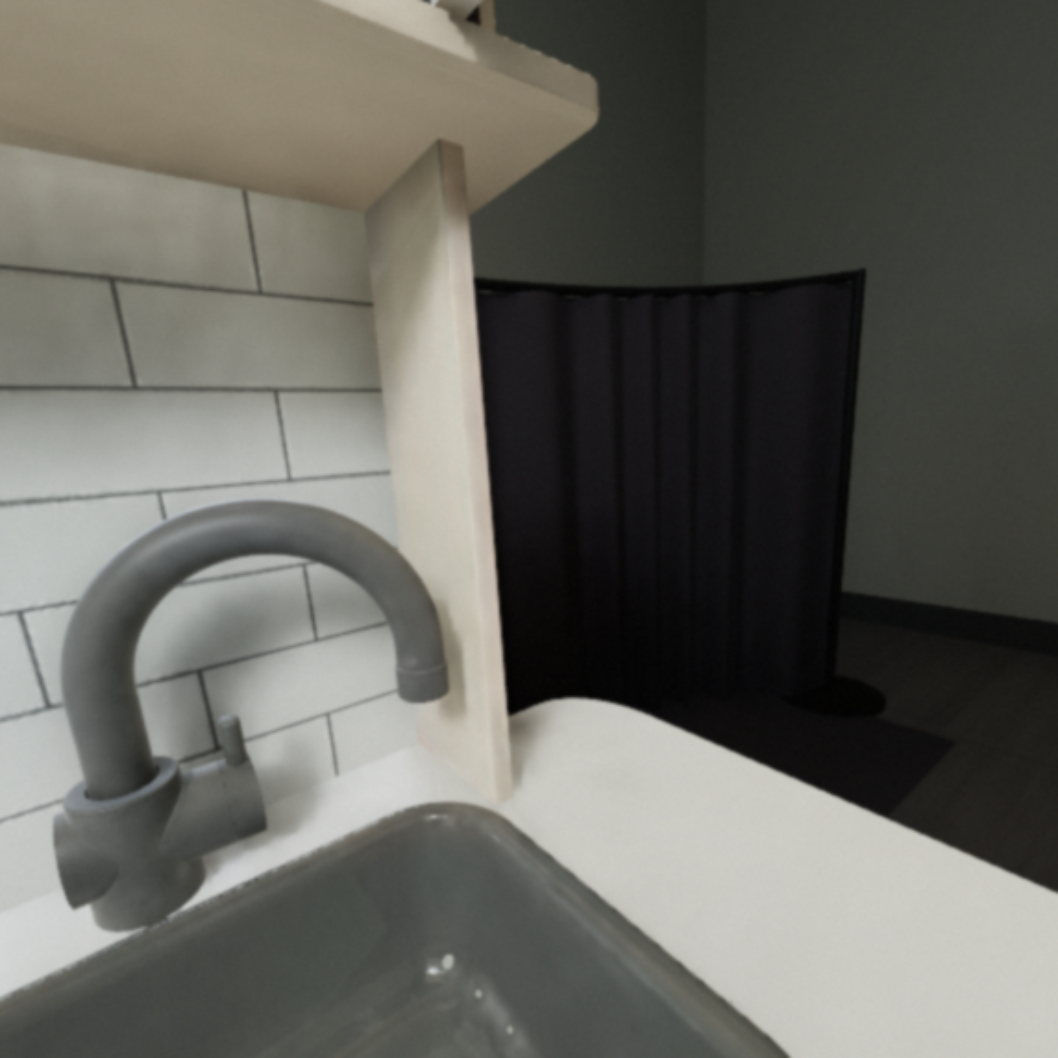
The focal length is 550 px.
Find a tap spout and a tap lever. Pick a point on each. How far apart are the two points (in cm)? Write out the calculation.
Tap spout: at (387, 579), depth ≈ 20.1 cm
Tap lever: at (237, 766), depth ≈ 21.3 cm
Gap in the image plane ≈ 9.5 cm
Depth gap = 21.3 - 20.1 = 1.2 cm
Total distance = sqrt(gap in the image plane^2 + depth gap^2) = sqrt(9.5^2 + 1.2^2) = 9.6 cm
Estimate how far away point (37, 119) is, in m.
0.161
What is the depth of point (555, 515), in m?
1.234
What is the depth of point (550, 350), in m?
1.161
